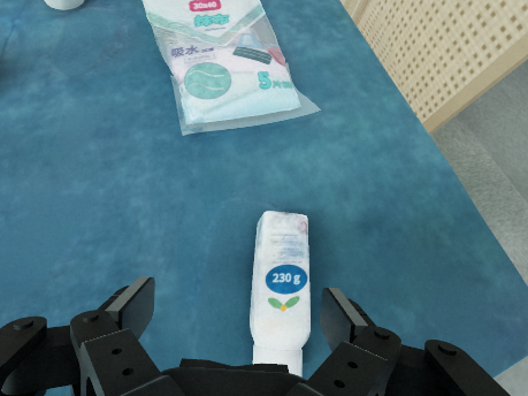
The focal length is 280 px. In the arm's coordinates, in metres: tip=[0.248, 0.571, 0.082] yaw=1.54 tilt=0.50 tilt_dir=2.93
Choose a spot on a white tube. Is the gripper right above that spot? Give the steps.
White tube: at (278, 326)
Going straight down, the gripper lands at: (224, 302)
Error right in the image ≈ 0.043 m
Error up in the image ≈ -0.017 m
Image right, in the arm's axes = (cos(yaw), sin(yaw)) = (cos(1.54), sin(1.54)) = (0.031, 1.000)
Image up, in the arm's axes = (-sin(yaw), cos(yaw)) = (-1.000, 0.031)
Move = error right × image right + error up × image up = 0.043 × (0.031, 1.000) + (-0.017) × (-1.000, 0.031) = (0.018, 0.042) m
New position = tip + move = (0.248, 0.571) + (0.018, 0.042) = (0.266, 0.613) m
Distance to move = √(0.018² + 0.042²) = 0.046 m
Lined up (within 0.02 m)? 0.046 ≥ 0.02, so no
